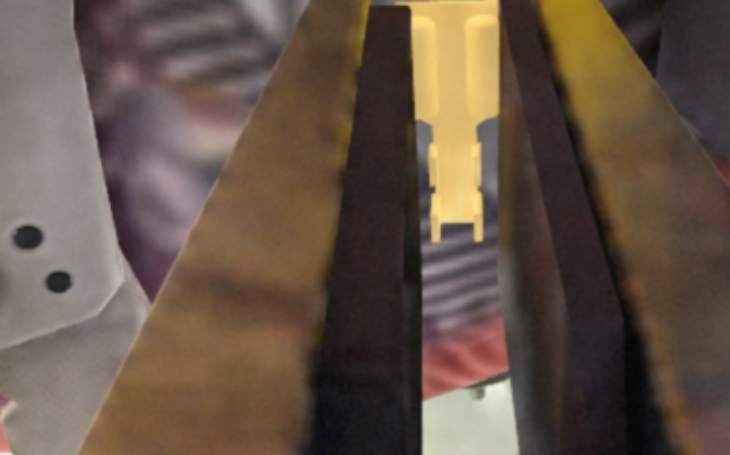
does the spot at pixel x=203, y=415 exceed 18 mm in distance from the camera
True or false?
True.

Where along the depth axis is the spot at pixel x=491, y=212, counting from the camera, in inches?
Approx. 5.1 in.

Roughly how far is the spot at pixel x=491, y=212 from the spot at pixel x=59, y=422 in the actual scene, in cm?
Approx. 6.3 cm.

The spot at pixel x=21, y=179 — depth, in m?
Approx. 0.112 m.

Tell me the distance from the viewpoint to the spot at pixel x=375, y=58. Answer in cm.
Approx. 6.1 cm.

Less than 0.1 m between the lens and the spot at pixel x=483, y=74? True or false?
True.

